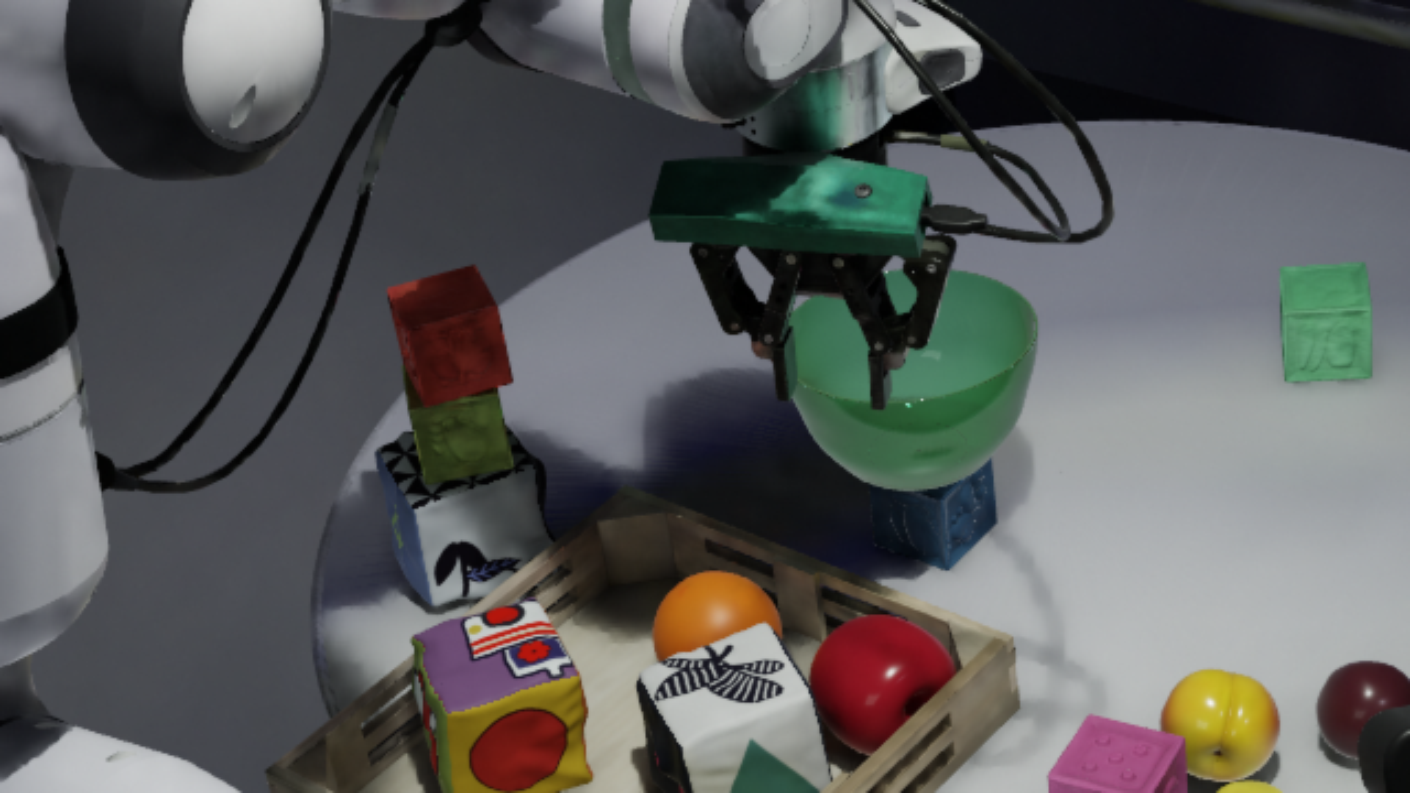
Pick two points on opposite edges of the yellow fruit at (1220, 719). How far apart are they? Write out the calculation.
Real size ≈ 6.0 cm
Endpoints: (1191, 674), (1255, 772)
Size in the image = √((1255 − 1191)² + (772 − 674)²) = 117 px
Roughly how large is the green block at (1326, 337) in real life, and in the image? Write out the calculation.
Real size ≈ 7.5 cm
Endpoints: (1323, 264), (1329, 380)
Size in the image = √((1329 − 1323)² + (380 − 264)²) = 116 px
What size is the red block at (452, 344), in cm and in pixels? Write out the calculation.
Real size ≈ 7.5 cm
Endpoints: (434, 275), (467, 396)
Size in the image = √((467 − 434)² + (396 − 275)²) = 125 px
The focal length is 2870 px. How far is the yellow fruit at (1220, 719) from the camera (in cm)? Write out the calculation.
Depth = focal length × real size ÷ size in the image = 2870 × 6.0 ÷ 117 = 147.2 cm
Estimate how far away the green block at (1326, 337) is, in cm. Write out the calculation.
Depth = focal length × real size ÷ size in the image = 2870 × 7.5 ÷ 116 = 185.6 cm
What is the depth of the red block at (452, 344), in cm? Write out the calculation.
Depth = focal length × real size ÷ size in the image = 2870 × 7.5 ÷ 125 = 172.2 cm
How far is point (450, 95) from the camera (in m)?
2.348
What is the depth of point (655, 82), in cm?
132.9
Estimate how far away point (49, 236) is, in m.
1.007
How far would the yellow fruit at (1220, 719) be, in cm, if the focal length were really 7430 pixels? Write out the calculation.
Depth = focal length × real size ÷ size in the image = 7430 × 6.0 ÷ 117 = 381.0 cm
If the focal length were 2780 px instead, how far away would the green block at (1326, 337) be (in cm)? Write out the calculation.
Depth = focal length × real size ÷ size in the image = 2780 × 7.5 ÷ 116 = 179.7 cm
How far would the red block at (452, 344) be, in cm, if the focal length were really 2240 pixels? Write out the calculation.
Depth = focal length × real size ÷ size in the image = 2240 × 7.5 ÷ 125 = 134.4 cm
